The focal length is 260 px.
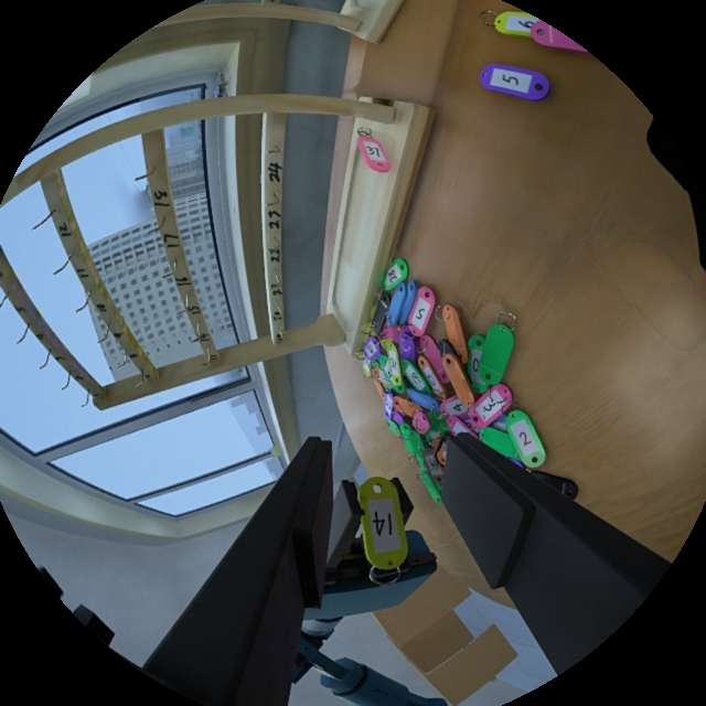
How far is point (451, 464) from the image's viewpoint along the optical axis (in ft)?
0.22

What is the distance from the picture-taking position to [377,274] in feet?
0.82

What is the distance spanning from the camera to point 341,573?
135 millimetres

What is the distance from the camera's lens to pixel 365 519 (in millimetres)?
108

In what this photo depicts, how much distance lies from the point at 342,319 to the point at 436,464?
0.22 metres

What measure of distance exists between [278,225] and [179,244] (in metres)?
0.09

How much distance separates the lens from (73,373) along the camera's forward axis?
174 mm

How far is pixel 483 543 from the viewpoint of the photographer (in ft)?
0.14

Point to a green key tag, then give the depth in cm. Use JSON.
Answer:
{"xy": [520, 423], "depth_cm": 16.3}

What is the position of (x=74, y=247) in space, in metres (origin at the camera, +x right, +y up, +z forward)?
(-0.212, 0.080, 0.107)

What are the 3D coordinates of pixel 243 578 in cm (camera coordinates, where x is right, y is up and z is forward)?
(-1.2, -2.5, 2.0)

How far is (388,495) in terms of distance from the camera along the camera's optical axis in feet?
0.39

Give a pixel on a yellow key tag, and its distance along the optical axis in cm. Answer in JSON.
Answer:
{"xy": [388, 535], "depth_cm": 10.5}

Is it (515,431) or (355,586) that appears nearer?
(355,586)

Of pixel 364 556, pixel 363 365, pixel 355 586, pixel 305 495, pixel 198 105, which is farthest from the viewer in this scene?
pixel 363 365

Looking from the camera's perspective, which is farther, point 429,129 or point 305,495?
point 429,129

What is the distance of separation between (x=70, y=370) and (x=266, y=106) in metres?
0.32

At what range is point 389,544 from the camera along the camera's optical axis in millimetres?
102

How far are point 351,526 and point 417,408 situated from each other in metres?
0.19

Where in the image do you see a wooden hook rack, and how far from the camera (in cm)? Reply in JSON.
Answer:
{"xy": [361, 266], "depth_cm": 27.5}
